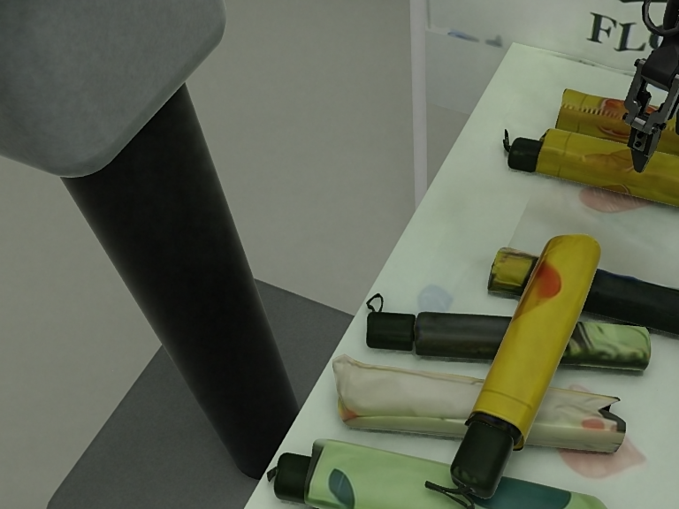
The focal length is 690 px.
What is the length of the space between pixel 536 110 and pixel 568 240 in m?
0.29

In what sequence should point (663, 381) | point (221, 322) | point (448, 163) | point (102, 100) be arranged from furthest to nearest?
point (448, 163)
point (221, 322)
point (663, 381)
point (102, 100)

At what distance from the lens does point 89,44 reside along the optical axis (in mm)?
430

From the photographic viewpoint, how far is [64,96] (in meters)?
0.43

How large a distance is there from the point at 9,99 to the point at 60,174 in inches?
2.75

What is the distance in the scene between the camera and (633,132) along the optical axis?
59.0cm

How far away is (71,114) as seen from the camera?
1.444 feet

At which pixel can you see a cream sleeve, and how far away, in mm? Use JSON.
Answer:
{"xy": [439, 403], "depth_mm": 588}

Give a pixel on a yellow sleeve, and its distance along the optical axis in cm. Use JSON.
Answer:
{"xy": [567, 268], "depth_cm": 61.0}

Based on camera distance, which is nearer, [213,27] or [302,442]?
[213,27]

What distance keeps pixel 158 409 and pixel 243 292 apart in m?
0.54

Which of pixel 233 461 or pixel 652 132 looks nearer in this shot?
pixel 652 132

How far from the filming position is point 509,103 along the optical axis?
0.87 m

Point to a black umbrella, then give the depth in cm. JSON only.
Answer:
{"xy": [445, 330], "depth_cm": 64.6}

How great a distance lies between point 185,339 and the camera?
752 millimetres

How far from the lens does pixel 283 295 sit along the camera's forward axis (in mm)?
1317

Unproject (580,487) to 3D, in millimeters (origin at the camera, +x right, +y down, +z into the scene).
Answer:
(203, 196, 580)

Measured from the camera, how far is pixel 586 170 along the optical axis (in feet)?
2.47

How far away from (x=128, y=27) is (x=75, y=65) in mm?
51

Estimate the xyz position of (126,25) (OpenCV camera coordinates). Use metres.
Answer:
(-0.140, -0.151, 0.454)
